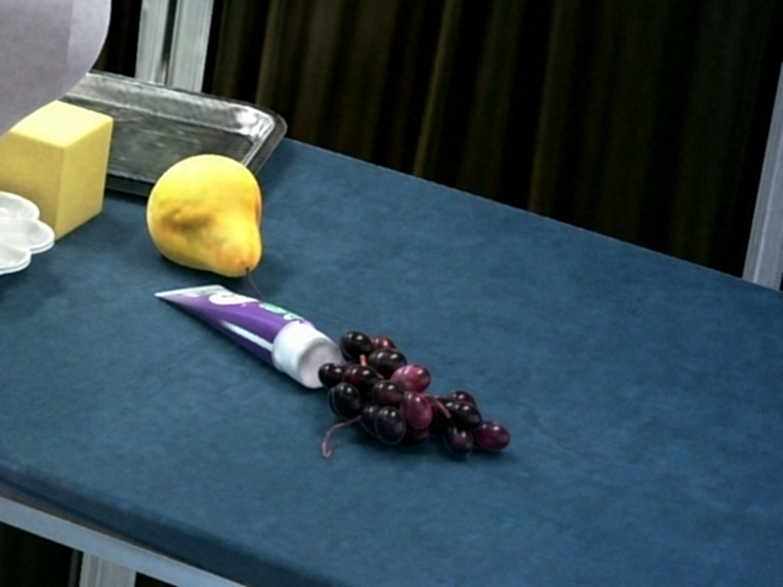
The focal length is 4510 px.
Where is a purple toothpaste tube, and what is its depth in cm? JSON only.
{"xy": [254, 335], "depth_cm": 281.6}
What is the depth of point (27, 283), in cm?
289.7
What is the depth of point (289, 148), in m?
3.178
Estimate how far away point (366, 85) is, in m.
3.316
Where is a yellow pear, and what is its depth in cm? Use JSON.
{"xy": [181, 223], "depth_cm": 292.5}
